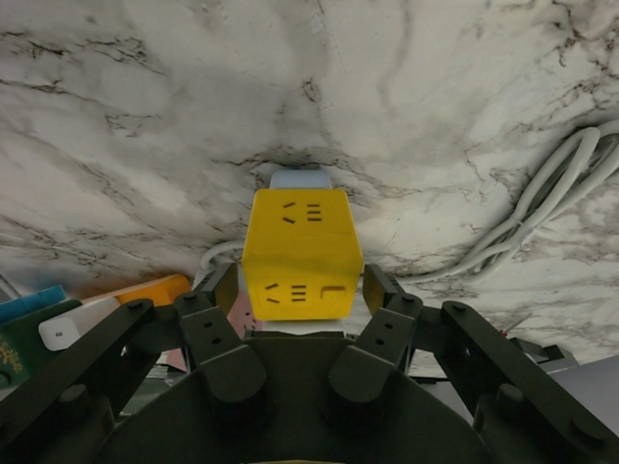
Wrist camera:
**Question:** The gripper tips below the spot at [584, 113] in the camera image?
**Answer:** Yes.

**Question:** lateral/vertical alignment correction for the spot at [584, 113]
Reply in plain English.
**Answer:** Along its own axes, the gripper should go toward the spot at [584, 113] by 18.2 centimetres right and 9.8 centimetres up.

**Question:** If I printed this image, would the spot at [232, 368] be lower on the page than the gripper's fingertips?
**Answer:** Yes.

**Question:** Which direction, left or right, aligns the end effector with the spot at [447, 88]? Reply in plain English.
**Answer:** To center on the spot at [447, 88], the arm must translate right.

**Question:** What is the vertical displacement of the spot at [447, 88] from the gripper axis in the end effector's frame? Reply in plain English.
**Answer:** To bring the jaws onto the spot at [447, 88] vertically in the wrist view, the gripper should travel 10.9 centimetres up.

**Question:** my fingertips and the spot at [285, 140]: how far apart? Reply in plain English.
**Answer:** The Euclidean distance from the gripper fingertips to the spot at [285, 140] is 8.9 centimetres.

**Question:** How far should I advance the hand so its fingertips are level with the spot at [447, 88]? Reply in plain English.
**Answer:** For the fingertips to be even with the spot at [447, 88], the arm must advance 2.1 centimetres.

